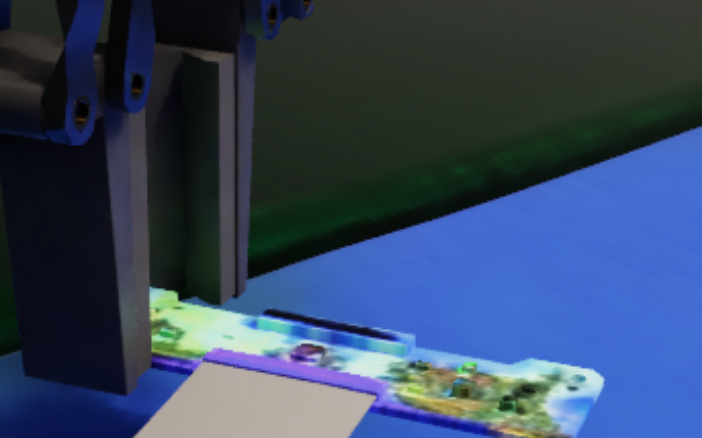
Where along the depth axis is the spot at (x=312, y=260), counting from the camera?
0.431 metres.
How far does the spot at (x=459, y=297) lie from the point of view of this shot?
0.410 metres.
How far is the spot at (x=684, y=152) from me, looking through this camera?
0.532 metres.
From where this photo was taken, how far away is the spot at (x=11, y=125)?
0.253 metres.
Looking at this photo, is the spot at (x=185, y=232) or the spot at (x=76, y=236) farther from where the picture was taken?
The spot at (x=185, y=232).
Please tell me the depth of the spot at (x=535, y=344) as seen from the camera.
0.385 metres.
